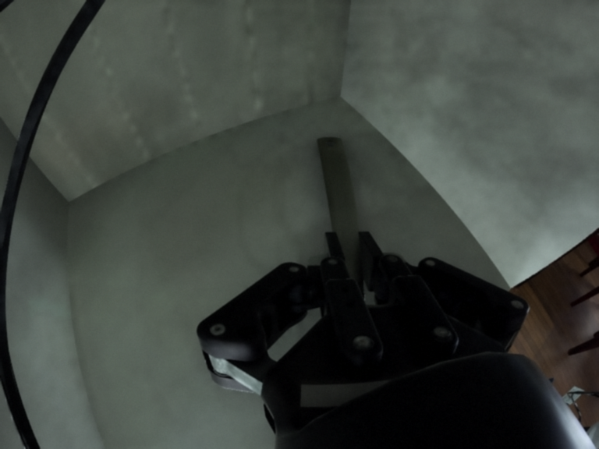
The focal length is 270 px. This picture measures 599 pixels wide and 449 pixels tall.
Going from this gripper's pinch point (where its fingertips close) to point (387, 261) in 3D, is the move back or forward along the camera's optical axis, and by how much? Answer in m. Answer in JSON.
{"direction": "back", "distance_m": 0.048}

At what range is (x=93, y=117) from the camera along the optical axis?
7.13 inches

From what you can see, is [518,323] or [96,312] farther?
[96,312]

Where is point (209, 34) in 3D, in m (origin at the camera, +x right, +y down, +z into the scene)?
(-0.076, -0.160, 0.183)

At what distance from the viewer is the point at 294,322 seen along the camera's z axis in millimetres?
120

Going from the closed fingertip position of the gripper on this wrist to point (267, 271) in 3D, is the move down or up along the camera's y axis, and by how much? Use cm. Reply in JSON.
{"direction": "down", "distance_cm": 2.0}

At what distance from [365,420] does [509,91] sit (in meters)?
0.19

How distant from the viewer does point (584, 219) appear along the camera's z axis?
0.10 meters

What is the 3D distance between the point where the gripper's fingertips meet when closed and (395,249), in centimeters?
5.4

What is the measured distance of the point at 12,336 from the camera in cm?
9.0

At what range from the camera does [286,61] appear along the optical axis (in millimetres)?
241

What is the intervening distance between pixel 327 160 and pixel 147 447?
258mm

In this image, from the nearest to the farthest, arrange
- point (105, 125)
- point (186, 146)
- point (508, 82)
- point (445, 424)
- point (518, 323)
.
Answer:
point (445, 424)
point (518, 323)
point (508, 82)
point (105, 125)
point (186, 146)

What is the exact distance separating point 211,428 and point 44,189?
257 mm

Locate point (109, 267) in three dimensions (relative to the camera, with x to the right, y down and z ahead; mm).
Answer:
(-160, 36, 189)

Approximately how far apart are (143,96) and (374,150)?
0.23m

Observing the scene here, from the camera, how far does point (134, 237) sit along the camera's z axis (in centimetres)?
20.5

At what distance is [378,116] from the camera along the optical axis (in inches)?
10.46

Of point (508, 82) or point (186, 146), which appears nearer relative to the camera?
point (508, 82)

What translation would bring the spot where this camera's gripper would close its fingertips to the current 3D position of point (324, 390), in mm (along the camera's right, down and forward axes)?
(-23, 29, -111)

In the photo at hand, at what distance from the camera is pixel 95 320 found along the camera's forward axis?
165 millimetres

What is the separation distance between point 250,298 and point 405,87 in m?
0.22

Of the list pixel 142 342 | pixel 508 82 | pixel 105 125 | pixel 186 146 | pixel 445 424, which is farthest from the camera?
pixel 186 146

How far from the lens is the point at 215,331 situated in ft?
0.27

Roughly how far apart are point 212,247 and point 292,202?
74mm

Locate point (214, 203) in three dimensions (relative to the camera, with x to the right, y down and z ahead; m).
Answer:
(-0.072, -0.017, 0.223)

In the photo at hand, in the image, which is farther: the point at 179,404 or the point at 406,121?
the point at 406,121
